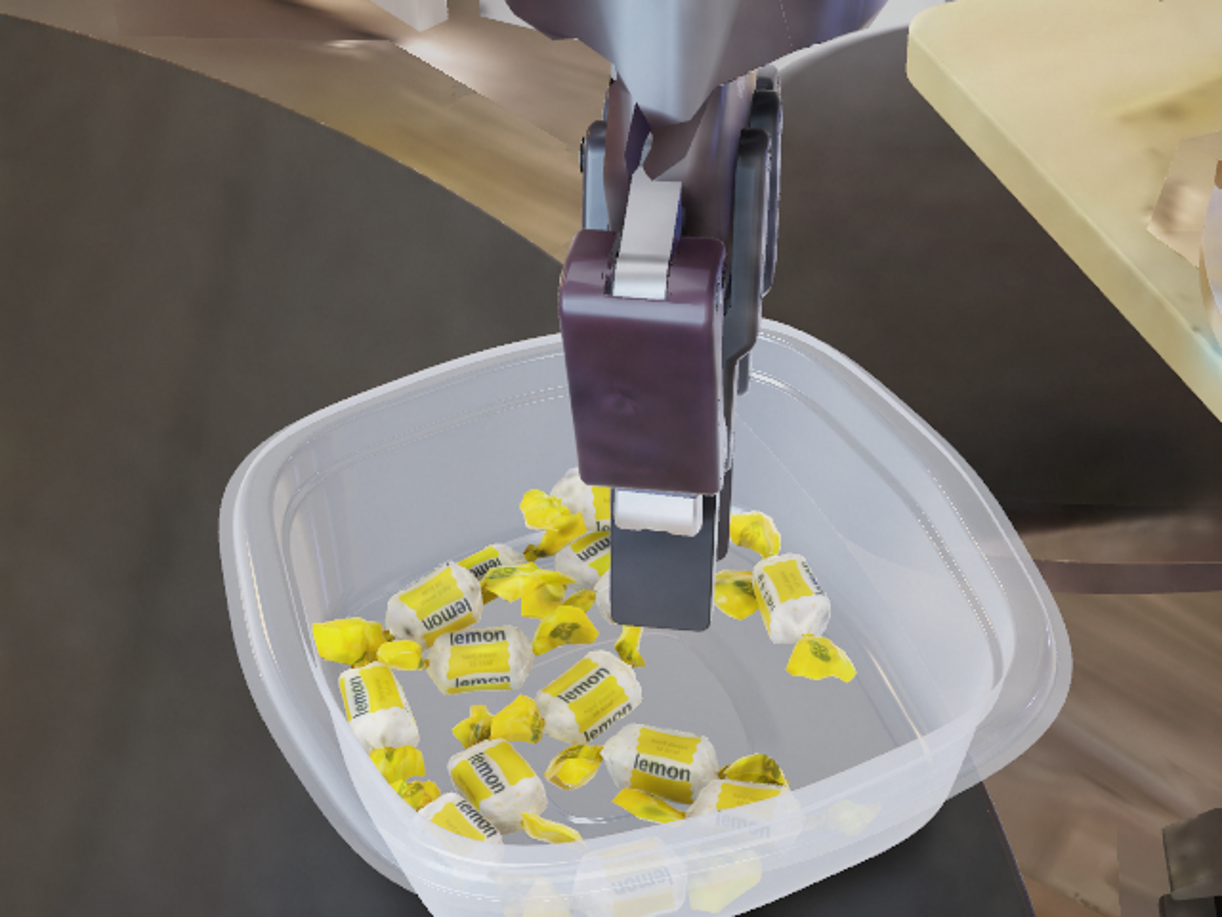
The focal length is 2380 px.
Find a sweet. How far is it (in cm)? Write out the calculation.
Pixel: (686, 755)
Edge pixels: (561, 752), (788, 780)
Span in the image = √((788 - 561)² + (780 - 752)²) = 229 px
True span ≈ 5.3 cm
Distance from the camera = focal length × true span / span in the image = 2380 × 5.3 / 229 = 55.1 cm
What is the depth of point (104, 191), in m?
0.751
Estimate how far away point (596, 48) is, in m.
0.425
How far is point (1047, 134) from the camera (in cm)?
78.0
